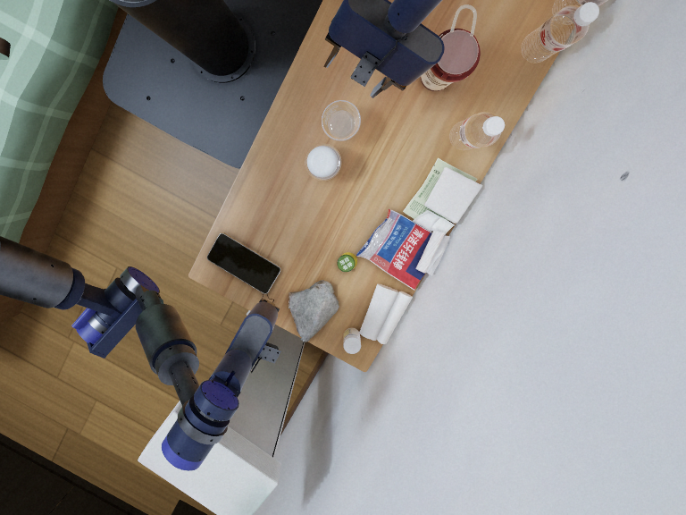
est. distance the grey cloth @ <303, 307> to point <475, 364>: 506 millimeters
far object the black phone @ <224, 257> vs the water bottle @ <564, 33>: the black phone
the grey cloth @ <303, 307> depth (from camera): 1073 millimeters
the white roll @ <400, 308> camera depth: 1057 millimeters
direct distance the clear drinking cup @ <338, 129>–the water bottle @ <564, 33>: 437 millimeters
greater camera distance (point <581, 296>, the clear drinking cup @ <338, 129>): the clear drinking cup @ <338, 129>
